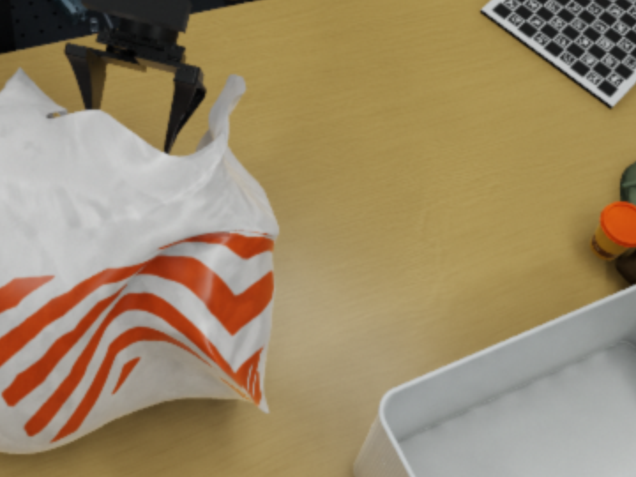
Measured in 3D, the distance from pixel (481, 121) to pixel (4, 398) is 0.674 m.
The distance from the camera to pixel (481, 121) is 1.232 m.
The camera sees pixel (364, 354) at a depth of 1.049 m.
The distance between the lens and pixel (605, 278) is 1.151 m.
